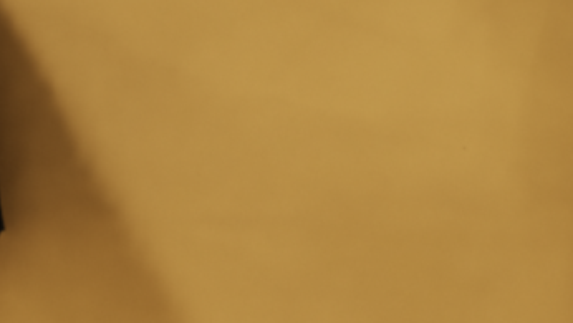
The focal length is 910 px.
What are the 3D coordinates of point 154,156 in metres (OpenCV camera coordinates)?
(-0.012, 0.000, 0.084)

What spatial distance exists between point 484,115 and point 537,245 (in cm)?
1.3

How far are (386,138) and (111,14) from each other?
2.6 centimetres

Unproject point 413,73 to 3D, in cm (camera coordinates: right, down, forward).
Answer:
(1.1, -0.7, 7.7)

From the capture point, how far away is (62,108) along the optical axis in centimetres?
8.5

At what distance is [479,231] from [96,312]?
0.040 metres

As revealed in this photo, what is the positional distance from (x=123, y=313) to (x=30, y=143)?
0.76 inches

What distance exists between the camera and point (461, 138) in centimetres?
7.7

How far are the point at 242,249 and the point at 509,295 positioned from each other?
1.00 inches

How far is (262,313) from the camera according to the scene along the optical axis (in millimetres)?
89

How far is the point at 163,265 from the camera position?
0.089 m

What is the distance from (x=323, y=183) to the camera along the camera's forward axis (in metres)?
0.081

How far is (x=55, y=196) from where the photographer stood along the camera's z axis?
3.47 inches

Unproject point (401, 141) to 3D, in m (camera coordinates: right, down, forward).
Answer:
(0.010, -0.002, 0.079)

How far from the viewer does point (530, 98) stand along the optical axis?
0.246ft

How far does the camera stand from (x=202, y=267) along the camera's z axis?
88 mm

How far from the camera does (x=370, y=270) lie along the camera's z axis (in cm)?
8.4
